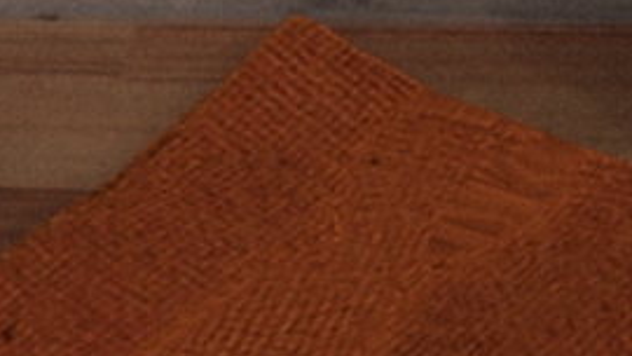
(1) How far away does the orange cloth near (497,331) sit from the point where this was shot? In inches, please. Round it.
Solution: Somewhere near 20 inches.
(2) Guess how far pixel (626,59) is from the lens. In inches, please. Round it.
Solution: 23 inches, roughly.
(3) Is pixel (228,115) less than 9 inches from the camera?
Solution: no
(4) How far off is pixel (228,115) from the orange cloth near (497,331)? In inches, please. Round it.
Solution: Looks like 3 inches.
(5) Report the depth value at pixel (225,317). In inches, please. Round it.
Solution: It's about 21 inches away.
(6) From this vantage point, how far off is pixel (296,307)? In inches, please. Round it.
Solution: It's about 21 inches away.
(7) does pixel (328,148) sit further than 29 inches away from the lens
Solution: no
